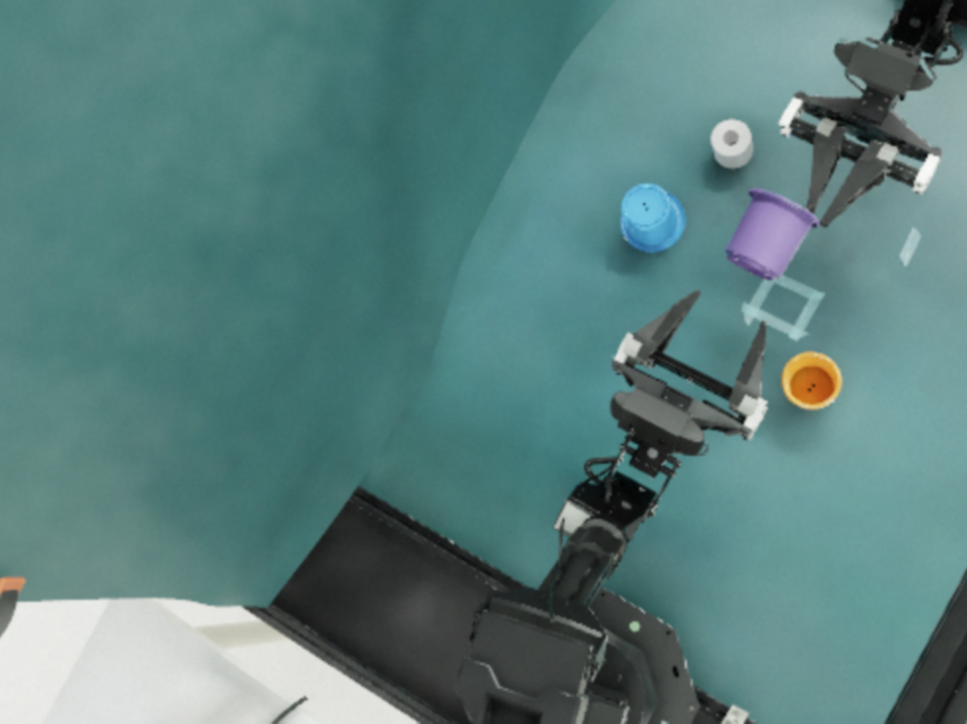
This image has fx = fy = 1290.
The orange cup @ x=821, y=365 is approximately 0.06 meters in width.
From the viewpoint of this photo, the blue cup @ x=644, y=227 is 1.45 meters away.
The estimated width of the purple cup @ x=774, y=241 is 0.06 meters.
